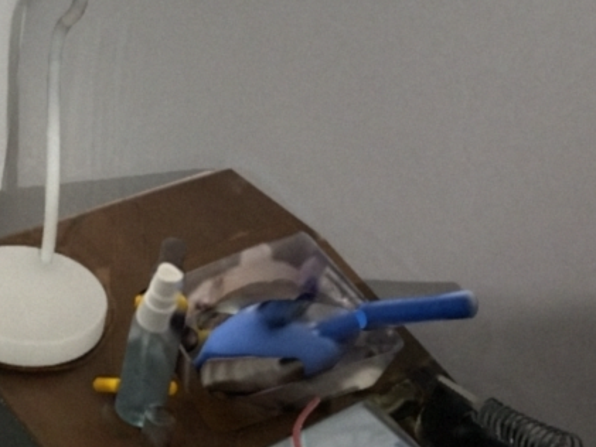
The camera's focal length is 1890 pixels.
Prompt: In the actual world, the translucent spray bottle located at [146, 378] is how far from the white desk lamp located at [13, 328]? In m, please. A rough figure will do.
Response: 0.1 meters

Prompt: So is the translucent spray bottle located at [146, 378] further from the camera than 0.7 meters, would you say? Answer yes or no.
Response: Yes

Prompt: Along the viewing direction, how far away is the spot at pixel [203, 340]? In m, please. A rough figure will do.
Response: 1.3 meters

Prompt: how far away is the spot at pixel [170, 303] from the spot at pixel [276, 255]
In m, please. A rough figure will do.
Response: 0.2 meters

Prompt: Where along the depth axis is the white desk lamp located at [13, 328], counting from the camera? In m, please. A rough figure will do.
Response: 1.2 meters

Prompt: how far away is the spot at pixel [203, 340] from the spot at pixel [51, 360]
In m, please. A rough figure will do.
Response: 0.1 meters

